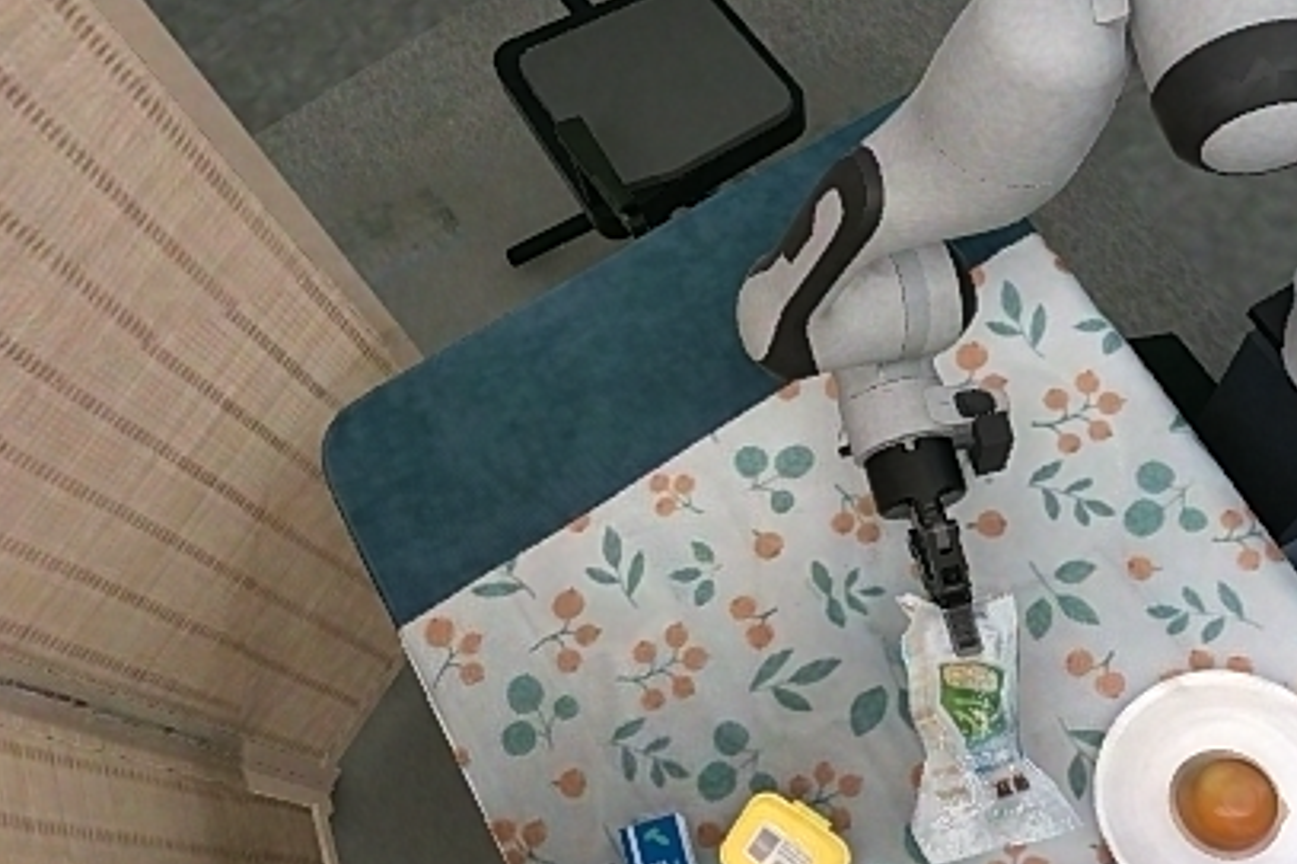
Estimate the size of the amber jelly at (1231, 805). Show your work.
True size ≈ 8.5 cm
Edges: (1169, 805), (1283, 805)
Size in the image = 1283 - 1169 = 114 px
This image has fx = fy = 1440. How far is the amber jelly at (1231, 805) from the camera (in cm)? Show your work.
Depth = focal length · true size / size in the image = 1440 · 8.5 / 114 = 107.4 cm
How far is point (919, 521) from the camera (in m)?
1.12
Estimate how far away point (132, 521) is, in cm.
132.7
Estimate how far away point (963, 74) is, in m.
0.82
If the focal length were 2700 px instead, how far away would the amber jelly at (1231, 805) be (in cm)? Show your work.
Depth = focal length · true size / size in the image = 2700 · 8.5 / 114 = 201.3 cm
